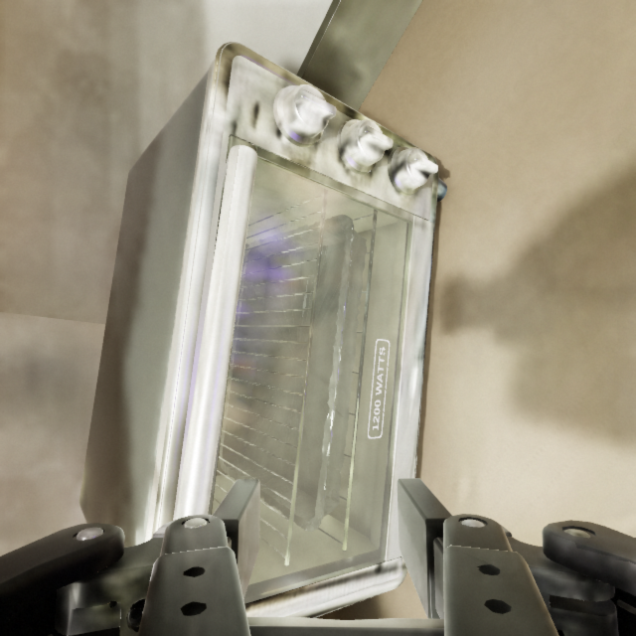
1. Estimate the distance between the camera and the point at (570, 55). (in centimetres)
It's about 37.5 cm away.
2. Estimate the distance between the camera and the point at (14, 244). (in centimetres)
It's about 60.6 cm away.
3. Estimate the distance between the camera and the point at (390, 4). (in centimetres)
It's about 52.7 cm away.
